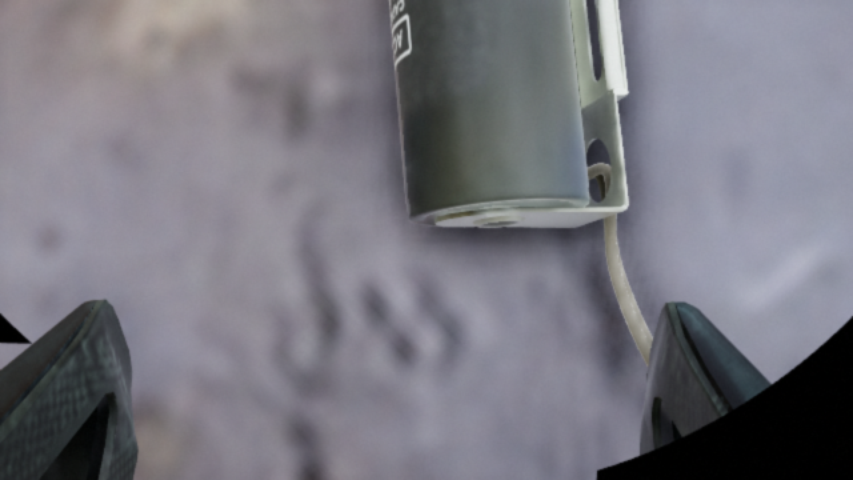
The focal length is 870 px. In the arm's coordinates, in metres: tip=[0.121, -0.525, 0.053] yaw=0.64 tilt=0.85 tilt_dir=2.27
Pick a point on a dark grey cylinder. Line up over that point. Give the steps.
Dark grey cylinder: at (529, 127)
Going straight down, the gripper lands at: (419, 338)
Error right in the picture ~ 0.022 m
Error up in the picture ~ 0.036 m
Picture right, in the arm's axes = (cos(yaw), sin(yaw)) = (cos(0.64), sin(0.64)) = (0.802, 0.597)
Picture up, in the arm's axes = (-sin(yaw), cos(yaw)) = (-0.597, 0.802)
Move = error right * picture right + error up * picture up = 0.022 * (0.802, 0.597) + 0.036 * (-0.597, 0.802) = (-0.004, 0.042) m
Target = tip + move = (0.121, -0.525) + (-0.004, 0.042) = (0.117, -0.483) m
Distance to move = sqrt((-0.004)**2 + 0.042**2) = 0.042 m
Lined up before moving (within 0.02 m)? 0.042 >= 0.02, so no
